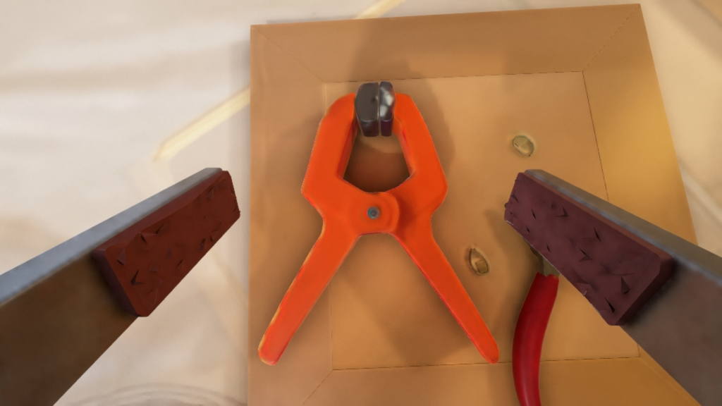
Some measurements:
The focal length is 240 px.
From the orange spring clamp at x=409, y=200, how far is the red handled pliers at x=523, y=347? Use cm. My estimate is 9.8 centimetres.
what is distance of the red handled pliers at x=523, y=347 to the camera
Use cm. It's roughly 12.5 centimetres from the lens.
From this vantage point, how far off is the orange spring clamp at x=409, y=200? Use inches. Its depth is about 4.9 inches.
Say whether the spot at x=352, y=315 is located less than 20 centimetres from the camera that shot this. yes
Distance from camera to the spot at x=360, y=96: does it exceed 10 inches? no
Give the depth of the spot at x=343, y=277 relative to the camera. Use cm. The spot at x=343, y=277 sits about 14.0 centimetres away.
